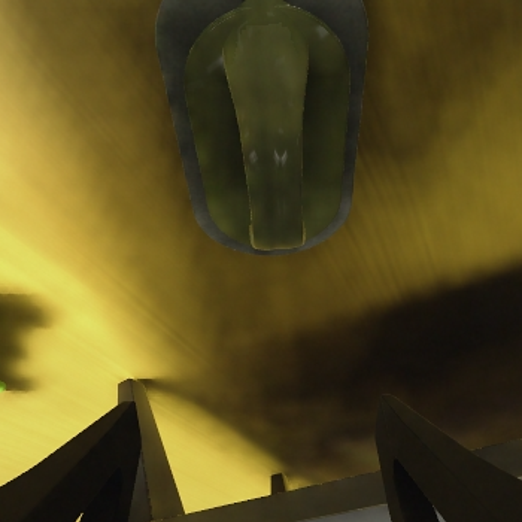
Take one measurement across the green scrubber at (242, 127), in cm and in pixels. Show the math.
Actual size ≈ 7.7 cm
Edge pixels: (174, 127), (359, 127)
Size in the image = 359 - 174 = 185 px
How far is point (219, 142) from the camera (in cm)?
18.2
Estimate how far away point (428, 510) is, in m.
0.093
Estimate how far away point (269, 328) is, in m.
0.326
